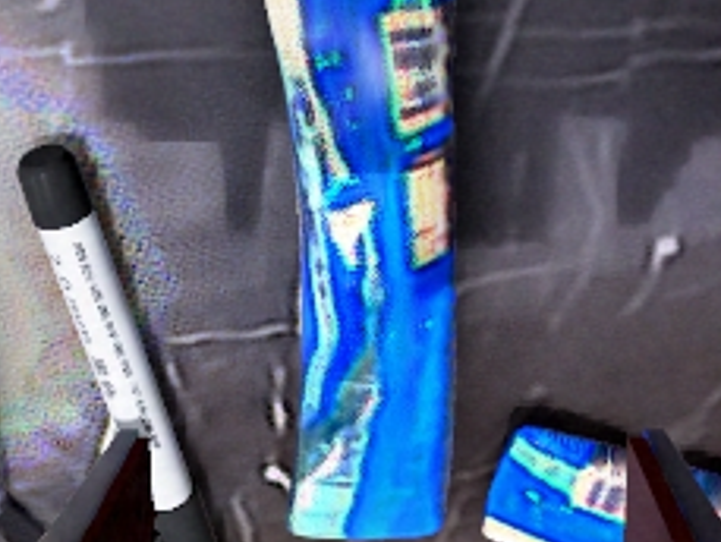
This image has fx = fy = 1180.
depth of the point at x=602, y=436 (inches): 12.4
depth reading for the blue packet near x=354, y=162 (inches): 9.6
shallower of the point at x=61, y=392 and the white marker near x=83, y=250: white marker near x=83, y=250
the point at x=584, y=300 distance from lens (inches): 11.3
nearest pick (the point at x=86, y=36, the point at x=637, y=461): point at x=637, y=461
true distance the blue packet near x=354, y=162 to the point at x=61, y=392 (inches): 4.4
